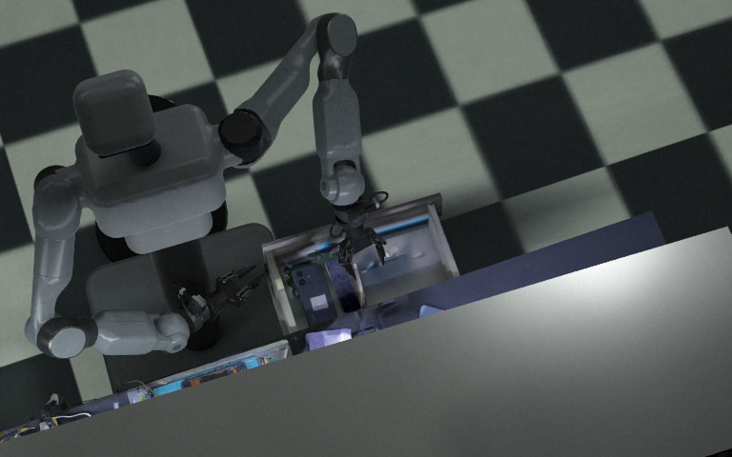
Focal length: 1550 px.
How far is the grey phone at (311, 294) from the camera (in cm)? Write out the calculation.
Real size ~ 7.8 cm
Opposite edges: (300, 299), (329, 289)
Size in the image = sqrt((329 - 300)**2 + (299 - 289)**2) = 31 px
Depth = focal length * real size / size in the image = 1550 * 7.8 / 31 = 390.0 cm
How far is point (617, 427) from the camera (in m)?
3.243
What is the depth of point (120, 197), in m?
3.420
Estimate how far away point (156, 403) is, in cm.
327.6
